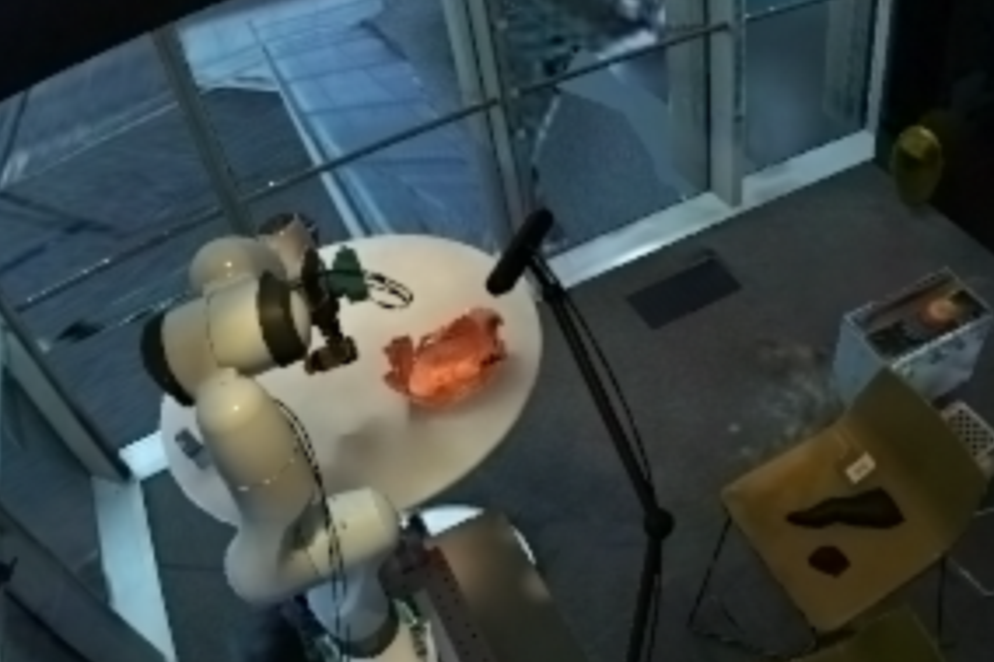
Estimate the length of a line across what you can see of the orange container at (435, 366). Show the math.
Actual size ≈ 26.2 cm
Opposite edges: (387, 385), (503, 340)
Apparent size = sqrt((503 - 387)^2 + (385 - 340)^2) = 124 px
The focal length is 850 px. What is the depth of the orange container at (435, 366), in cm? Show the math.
Depth = focal length * actual size / apparent size = 850 * 26.2 / 124 = 179.6 cm
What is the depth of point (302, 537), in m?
1.082
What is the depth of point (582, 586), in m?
2.584
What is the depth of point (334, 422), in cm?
174.4
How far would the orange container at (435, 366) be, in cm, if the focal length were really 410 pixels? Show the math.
Depth = focal length * actual size / apparent size = 410 * 26.2 / 124 = 86.6 cm
